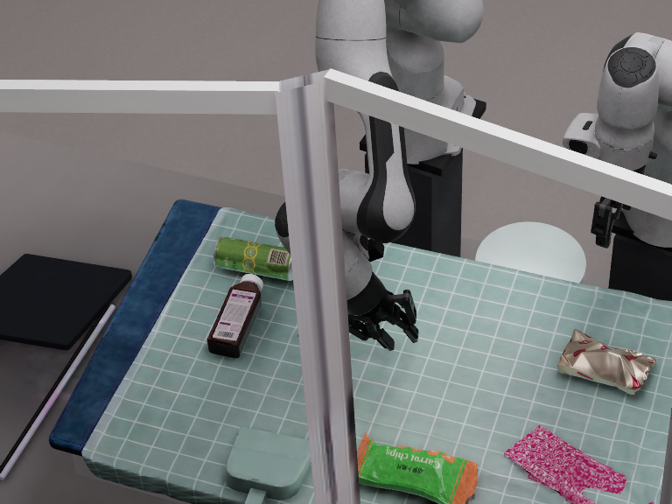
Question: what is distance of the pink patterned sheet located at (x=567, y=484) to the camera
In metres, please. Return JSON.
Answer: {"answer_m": 2.9}

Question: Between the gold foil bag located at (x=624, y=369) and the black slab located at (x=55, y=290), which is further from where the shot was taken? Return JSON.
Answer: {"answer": "black slab"}

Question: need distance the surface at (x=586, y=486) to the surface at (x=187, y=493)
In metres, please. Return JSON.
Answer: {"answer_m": 0.6}

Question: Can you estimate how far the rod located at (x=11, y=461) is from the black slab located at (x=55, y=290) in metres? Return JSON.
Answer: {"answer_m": 0.5}

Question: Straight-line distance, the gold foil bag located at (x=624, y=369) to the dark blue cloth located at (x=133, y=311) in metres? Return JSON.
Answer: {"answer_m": 0.9}

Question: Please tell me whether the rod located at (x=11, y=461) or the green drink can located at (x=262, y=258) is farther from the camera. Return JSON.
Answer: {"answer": "rod"}

